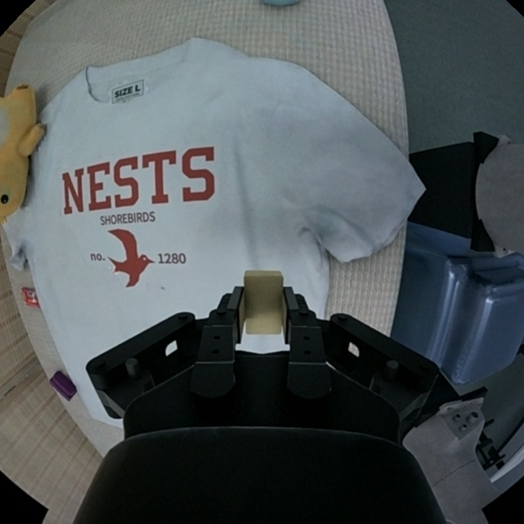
### How far do you have to raise or lower the gripper, in its own frame, to point straight at the yellow plush toy at (11,185)?
12.3 centimetres up.

### How far in front of the tool tip does the yellow plush toy at (11,185) sit along the gripper's axis, ignoring sideways offset?
7.8 centimetres.

### How far do the fingertips need to slide left or right to match up with the yellow plush toy at (11,185)?
36.5 centimetres left.

